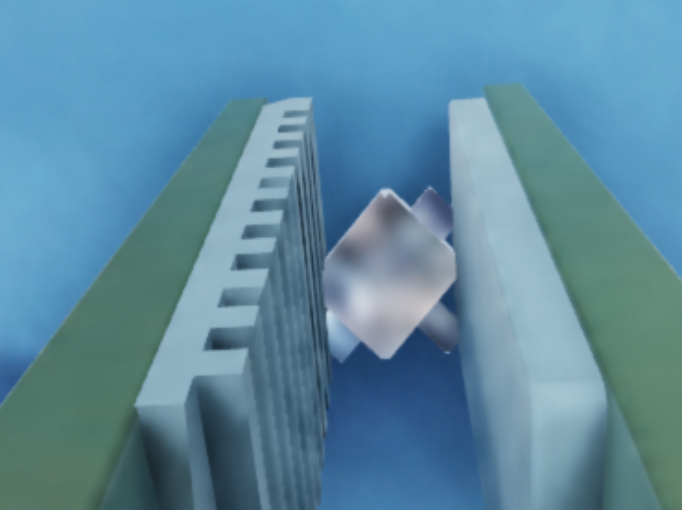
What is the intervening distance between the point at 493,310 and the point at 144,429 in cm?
2.1

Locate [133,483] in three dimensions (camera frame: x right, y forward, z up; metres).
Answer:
(-0.008, 0.035, -0.009)

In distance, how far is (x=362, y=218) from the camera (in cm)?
7.9

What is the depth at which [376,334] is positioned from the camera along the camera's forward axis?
8.0 centimetres

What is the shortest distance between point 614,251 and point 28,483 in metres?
0.029

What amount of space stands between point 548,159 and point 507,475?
22 mm

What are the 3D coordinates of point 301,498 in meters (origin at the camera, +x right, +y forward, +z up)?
(-0.002, 0.055, -0.015)

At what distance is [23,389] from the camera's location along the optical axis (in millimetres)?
37

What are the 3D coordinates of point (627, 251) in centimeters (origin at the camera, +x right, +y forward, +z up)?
(1.5, 4.5, 0.0)

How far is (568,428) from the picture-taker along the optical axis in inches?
1.40

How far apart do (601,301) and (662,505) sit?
13 millimetres

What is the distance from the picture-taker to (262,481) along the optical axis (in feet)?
0.135

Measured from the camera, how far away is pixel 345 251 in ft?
0.260

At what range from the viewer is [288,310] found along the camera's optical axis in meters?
0.054

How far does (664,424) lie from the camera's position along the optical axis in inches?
1.25

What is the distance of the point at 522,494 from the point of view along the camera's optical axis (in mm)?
40
